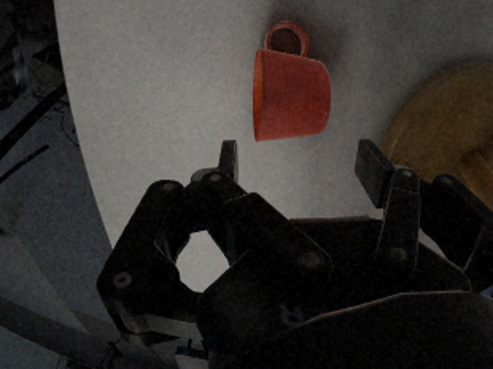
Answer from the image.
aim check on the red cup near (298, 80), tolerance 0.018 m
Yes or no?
No.
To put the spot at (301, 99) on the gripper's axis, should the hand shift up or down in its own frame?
up
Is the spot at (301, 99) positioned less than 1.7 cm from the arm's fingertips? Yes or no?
No.
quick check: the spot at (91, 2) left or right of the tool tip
left
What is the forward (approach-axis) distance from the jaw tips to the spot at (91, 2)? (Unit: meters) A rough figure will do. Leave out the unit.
0.06
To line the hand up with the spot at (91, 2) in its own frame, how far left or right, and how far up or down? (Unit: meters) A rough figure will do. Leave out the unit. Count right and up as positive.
-0.14, 0.09
